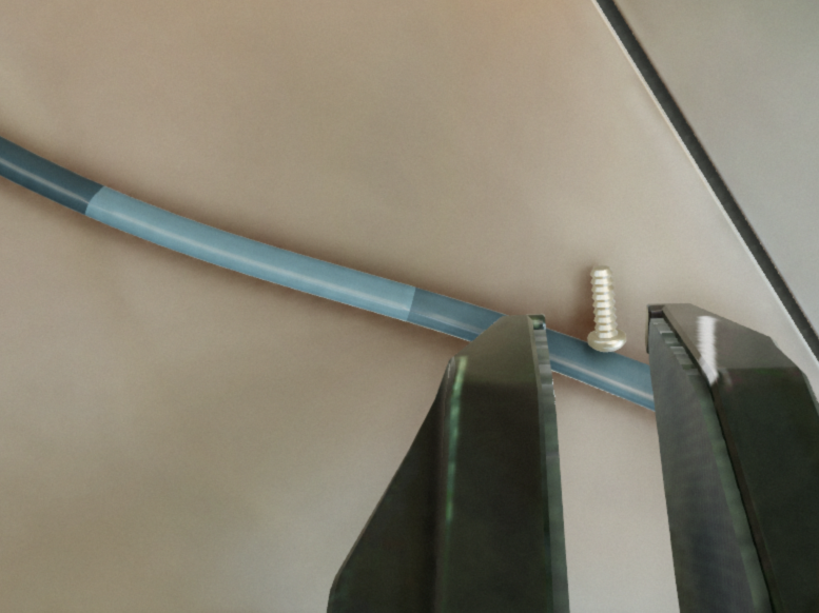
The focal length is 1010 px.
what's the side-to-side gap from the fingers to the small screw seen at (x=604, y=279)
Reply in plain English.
Lining my fingers up with the small screw seen at (x=604, y=279) takes a sideways move of 0.1cm to the right.

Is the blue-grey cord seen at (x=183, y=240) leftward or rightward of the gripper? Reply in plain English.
Relative to the end effector, the blue-grey cord seen at (x=183, y=240) falls on the left.

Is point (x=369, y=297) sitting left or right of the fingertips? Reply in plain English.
To line up with point (x=369, y=297), the gripper must shift left.

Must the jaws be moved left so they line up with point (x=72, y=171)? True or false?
true

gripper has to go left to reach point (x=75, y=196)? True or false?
true

